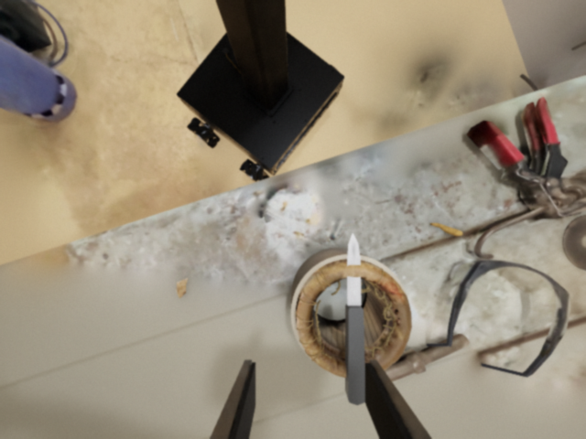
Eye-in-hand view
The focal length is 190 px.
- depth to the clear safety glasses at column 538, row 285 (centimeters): 29
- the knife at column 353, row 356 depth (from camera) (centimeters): 20
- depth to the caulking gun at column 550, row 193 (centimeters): 28
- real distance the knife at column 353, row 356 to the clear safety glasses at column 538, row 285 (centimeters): 32
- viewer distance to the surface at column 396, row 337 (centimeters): 21
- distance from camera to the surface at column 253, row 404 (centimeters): 10
